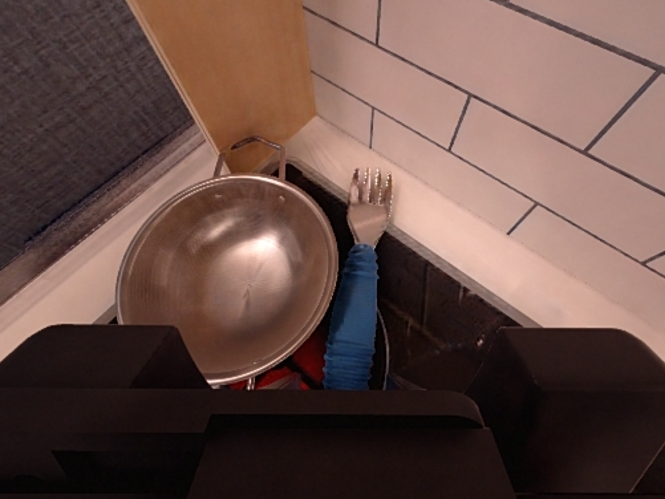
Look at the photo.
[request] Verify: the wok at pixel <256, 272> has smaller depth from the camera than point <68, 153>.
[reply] yes
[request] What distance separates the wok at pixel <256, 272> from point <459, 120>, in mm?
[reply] 127 millimeters
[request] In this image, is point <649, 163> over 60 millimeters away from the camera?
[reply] yes
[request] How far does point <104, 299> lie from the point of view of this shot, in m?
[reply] 0.194 meters
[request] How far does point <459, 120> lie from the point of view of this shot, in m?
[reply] 0.154 meters
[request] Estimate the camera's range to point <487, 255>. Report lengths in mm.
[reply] 189 millimeters
